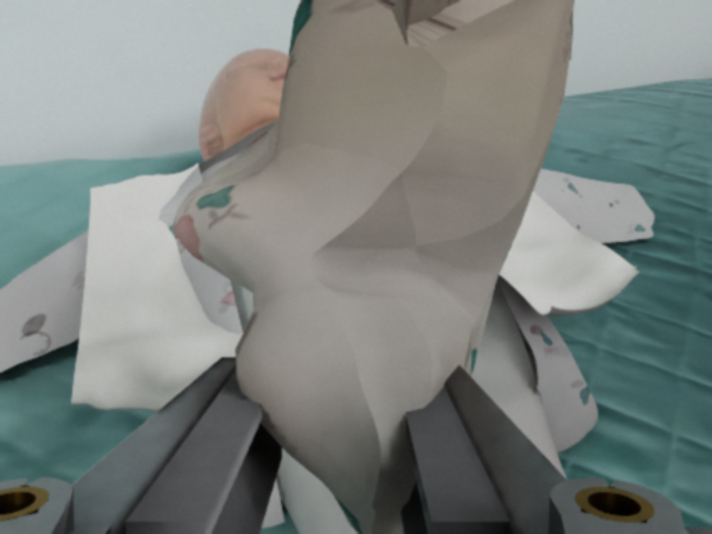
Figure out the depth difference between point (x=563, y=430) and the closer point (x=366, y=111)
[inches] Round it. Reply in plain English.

The additional distance from the camera to point (x=563, y=430), beyond point (x=366, y=111), is 9 inches.

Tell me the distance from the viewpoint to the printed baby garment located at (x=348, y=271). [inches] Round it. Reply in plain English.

Measured from the camera, the printed baby garment located at (x=348, y=271) is 4 inches away.

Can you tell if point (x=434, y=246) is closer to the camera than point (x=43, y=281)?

Yes

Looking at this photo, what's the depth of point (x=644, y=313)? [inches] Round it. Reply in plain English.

Seen from the camera, point (x=644, y=313) lies at a depth of 16 inches.

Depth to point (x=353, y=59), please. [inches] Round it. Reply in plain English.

Point (x=353, y=59) is at a depth of 4 inches.

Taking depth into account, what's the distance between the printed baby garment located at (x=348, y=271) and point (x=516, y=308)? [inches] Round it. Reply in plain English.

The estimated distance from point (x=516, y=308) to the printed baby garment located at (x=348, y=271) is 9 inches.

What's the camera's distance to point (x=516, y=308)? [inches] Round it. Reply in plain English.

Point (x=516, y=308) is at a depth of 13 inches.

